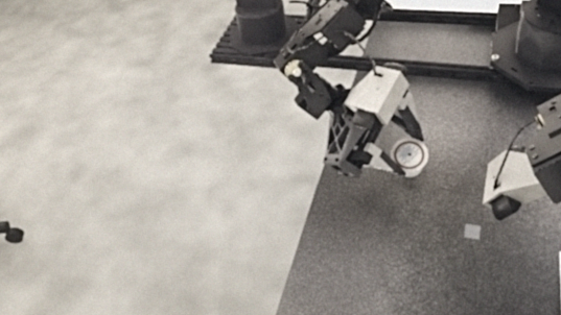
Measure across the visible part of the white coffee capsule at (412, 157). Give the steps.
Actual span: about 5.1 cm
Edge pixels: (399, 140), (421, 168)
Span in the image = sqrt((421 - 399)^2 + (168 - 140)^2) = 36 px
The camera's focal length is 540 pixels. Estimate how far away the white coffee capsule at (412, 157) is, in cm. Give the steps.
Distance from the camera = focal length * actual span / span in the image = 540 * 5.1 / 36 = 76.5 cm
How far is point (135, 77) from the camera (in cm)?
237.3
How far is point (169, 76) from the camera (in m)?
2.343
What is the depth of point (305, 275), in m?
0.717
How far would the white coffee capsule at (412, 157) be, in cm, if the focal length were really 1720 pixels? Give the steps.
Distance from the camera = focal length * actual span / span in the image = 1720 * 5.1 / 36 = 243.7 cm
